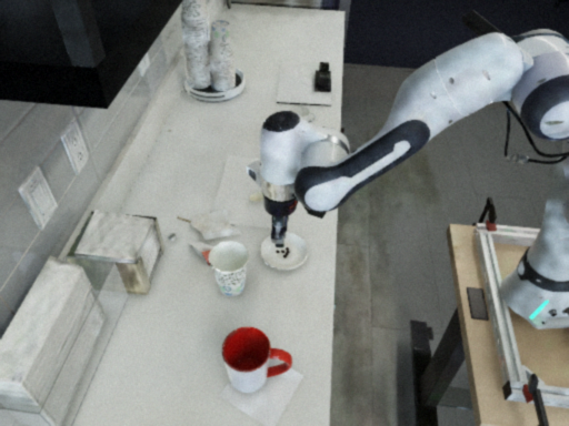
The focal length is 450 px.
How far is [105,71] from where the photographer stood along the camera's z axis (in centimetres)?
46.9

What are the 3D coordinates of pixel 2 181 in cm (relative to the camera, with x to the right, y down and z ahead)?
(-48.6, -5.5, 77.8)

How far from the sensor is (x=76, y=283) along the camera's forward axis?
0.848 metres

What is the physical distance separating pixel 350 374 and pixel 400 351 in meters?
0.244

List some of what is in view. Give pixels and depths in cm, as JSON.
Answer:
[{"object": "white plate", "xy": [281, 263], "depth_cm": 110.7}, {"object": "napkin", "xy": [256, 406], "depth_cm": 86.7}, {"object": "patterned paper cup", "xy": [228, 277], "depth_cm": 97.3}, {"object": "white board", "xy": [293, 87], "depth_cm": 168.5}]

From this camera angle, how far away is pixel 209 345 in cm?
95.5

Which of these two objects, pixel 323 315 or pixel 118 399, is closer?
pixel 118 399

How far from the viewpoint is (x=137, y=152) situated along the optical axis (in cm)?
130.2

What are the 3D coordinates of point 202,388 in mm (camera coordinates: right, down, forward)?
(-161, 347, 890)

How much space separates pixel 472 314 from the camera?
1.170 m

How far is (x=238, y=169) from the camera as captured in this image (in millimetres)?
1354

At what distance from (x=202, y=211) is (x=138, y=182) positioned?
0.229m

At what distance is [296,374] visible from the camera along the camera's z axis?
913mm

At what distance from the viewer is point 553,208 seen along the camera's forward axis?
958 millimetres

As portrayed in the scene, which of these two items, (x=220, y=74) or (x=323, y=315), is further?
(x=220, y=74)

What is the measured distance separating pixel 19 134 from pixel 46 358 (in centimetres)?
39.8

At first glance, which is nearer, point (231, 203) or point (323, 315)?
point (323, 315)

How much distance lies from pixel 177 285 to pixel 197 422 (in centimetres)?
32.0
